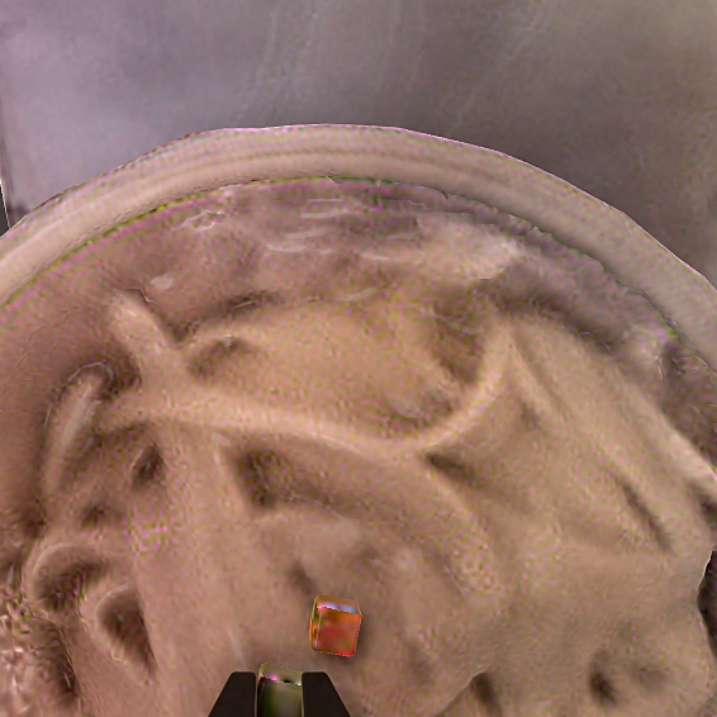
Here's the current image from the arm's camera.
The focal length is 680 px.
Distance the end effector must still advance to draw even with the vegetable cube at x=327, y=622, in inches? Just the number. 0.3
